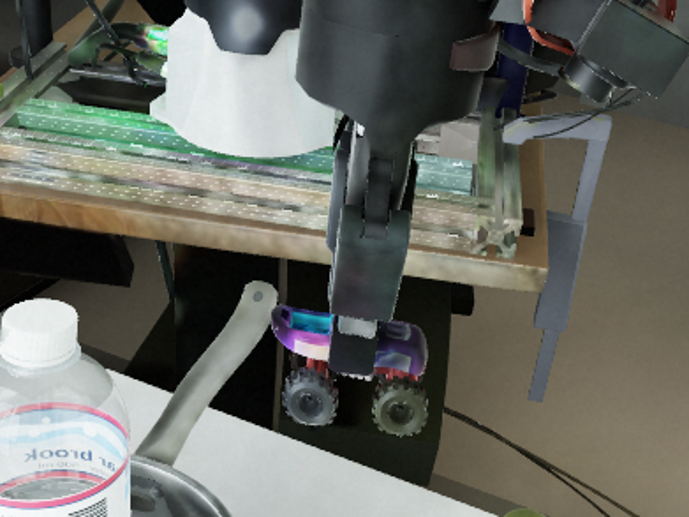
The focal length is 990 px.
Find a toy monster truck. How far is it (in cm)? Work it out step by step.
Pixel: (302, 337)
Edge pixels: (302, 308), (319, 424)
Size in pixels = sqrt((319 - 302)^2 + (424 - 308)^2) = 117 px
Actual size ≈ 5.7 cm
Depth = focal length * actual size / size in pixels = 990 * 5.7 / 117 = 48.2 cm
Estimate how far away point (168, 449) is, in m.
0.495
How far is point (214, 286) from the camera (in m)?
0.924
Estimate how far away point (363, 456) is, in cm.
146.1
